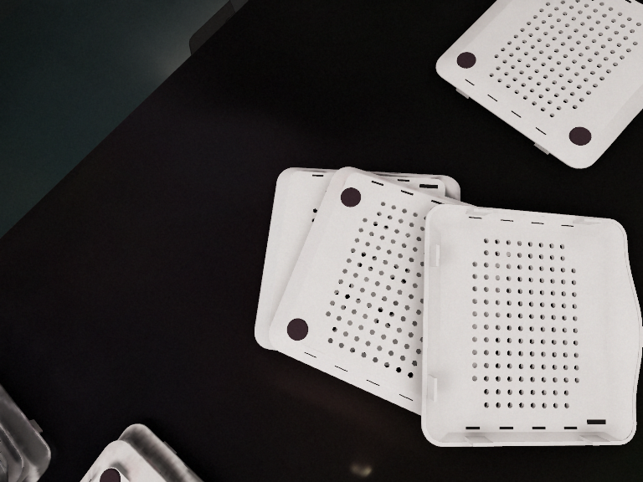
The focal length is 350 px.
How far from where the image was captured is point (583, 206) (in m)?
0.18

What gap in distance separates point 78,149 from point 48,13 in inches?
23.56

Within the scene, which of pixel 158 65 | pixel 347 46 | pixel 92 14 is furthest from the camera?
pixel 92 14

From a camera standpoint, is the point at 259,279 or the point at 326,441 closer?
the point at 326,441

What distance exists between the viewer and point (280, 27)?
23.6cm

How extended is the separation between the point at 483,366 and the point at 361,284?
64 mm

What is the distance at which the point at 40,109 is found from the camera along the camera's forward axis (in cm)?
120.1

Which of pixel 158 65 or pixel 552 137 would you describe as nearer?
pixel 552 137

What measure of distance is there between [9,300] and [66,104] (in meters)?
1.28

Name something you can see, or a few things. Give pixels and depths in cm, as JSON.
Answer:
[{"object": "white plastic cover", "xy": [602, 381], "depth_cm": 16.2}]

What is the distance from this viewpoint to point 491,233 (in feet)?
0.53

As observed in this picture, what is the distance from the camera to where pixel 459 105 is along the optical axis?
8.14 inches

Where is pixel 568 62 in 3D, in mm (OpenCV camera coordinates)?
(134, -97, 192)

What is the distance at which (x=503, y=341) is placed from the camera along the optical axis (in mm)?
157

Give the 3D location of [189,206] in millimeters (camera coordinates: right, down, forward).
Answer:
(-81, -21, 216)

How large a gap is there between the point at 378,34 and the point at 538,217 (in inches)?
5.91

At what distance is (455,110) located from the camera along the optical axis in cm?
20.6

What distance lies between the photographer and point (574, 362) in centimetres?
16.1
